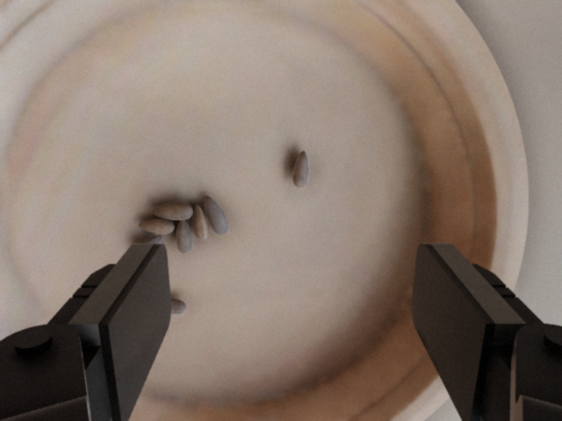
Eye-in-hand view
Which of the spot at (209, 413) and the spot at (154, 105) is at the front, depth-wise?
spot at (154, 105)
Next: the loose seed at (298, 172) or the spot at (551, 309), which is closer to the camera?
loose seed at (298, 172)
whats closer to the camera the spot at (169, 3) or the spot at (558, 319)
spot at (169, 3)
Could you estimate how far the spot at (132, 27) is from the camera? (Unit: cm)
16.0
